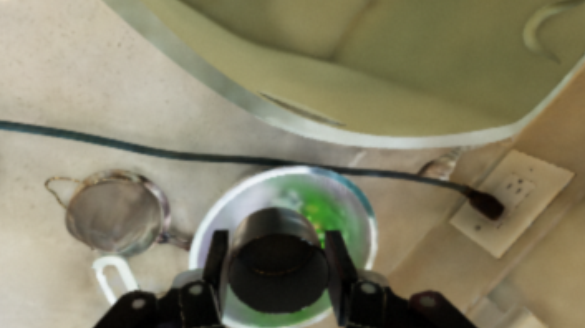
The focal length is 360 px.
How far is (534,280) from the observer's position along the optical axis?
1.358 ft

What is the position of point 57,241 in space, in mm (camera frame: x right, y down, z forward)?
(-253, 83, 370)

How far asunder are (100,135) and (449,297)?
1.426 ft

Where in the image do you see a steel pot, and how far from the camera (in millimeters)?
(120,259), 271 millimeters

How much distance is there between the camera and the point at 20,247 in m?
0.361

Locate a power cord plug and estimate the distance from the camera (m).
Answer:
[476,199], 0.444 m

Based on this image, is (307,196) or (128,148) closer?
(128,148)

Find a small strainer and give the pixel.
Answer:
(111, 227)

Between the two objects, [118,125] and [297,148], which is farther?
[297,148]

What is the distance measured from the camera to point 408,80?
286mm

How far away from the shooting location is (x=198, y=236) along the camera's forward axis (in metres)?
0.328

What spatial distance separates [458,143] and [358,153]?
0.227 meters

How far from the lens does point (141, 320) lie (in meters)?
0.114

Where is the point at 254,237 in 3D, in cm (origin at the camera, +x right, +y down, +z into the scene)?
(-1.6, 3.0, 14.9)

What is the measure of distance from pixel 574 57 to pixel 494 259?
11.88 inches

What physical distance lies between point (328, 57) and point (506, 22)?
6.82 inches

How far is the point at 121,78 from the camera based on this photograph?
1.068 ft

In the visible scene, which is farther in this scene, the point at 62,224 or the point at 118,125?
the point at 62,224

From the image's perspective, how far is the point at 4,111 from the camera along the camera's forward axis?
1.003 ft

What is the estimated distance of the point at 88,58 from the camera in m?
0.310
